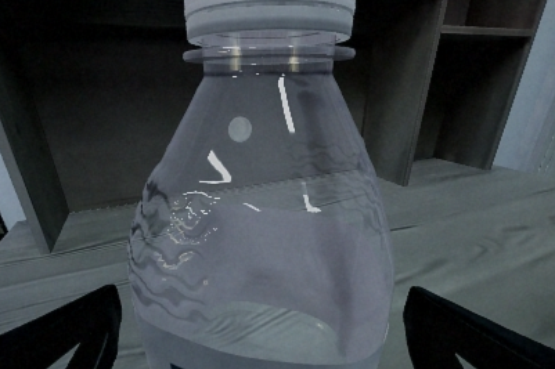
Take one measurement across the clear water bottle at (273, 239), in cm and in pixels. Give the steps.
Physical span ~ 5.0 cm
Edge pixels: (128, 239), (391, 239)
Apparent span = 391 - 128 = 263 px
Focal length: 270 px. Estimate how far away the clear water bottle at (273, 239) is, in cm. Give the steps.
Depth = focal length * physical span / apparent span = 270 * 5.0 / 263 = 5.1 cm
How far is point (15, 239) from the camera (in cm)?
39.1
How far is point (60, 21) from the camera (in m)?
0.37
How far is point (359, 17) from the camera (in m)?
0.51
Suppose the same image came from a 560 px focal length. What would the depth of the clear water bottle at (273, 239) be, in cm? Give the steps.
Depth = focal length * physical span / apparent span = 560 * 5.0 / 263 = 10.6 cm
